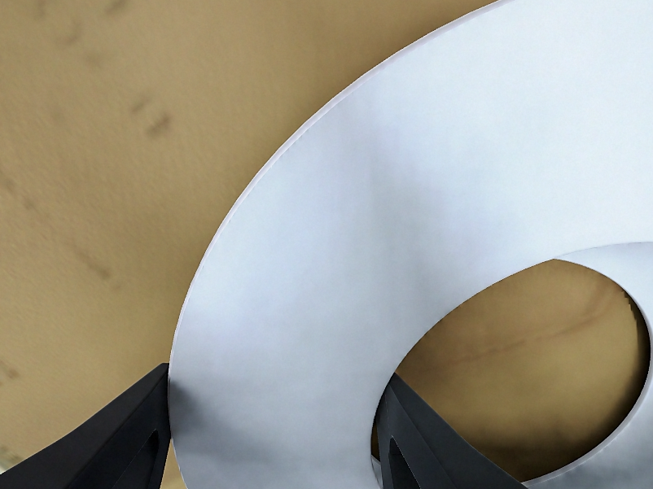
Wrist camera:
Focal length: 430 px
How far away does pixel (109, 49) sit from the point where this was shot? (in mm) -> 107 mm
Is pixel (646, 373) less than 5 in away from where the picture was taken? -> Nope
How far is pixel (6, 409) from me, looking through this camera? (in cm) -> 15.7 cm
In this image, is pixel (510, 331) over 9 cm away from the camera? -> Yep
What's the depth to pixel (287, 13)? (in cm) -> 10.6 cm
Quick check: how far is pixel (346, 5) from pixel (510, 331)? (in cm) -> 11.6 cm
